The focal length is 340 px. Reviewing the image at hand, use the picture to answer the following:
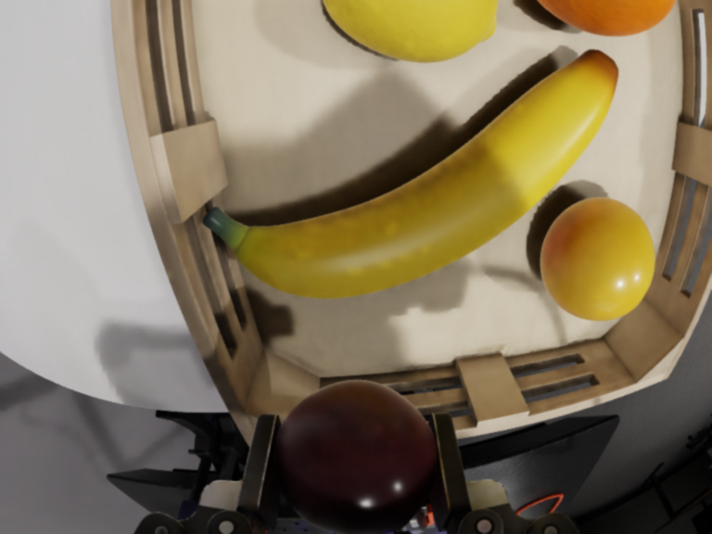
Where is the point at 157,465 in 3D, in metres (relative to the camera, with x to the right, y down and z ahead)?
(-0.816, 0.816, 1.060)

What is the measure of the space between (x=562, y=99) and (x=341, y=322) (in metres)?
0.150

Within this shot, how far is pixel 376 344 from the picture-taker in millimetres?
191

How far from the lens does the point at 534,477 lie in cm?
27.2

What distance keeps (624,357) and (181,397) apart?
320 millimetres

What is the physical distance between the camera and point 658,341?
15.6 centimetres

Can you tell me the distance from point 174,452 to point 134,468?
0.876ft

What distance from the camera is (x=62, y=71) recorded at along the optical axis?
0.366 feet

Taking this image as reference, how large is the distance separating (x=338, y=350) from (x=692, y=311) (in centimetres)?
22.5

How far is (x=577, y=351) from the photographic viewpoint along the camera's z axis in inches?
7.54

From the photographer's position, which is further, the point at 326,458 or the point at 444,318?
the point at 444,318

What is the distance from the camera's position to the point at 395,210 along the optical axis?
0.120 metres

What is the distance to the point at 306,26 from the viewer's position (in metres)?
0.113

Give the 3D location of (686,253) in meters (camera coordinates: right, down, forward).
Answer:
(0.204, -0.008, 0.139)

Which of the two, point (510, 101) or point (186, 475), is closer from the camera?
point (510, 101)

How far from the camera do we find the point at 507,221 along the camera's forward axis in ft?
0.387

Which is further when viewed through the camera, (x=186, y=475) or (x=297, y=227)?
(x=186, y=475)
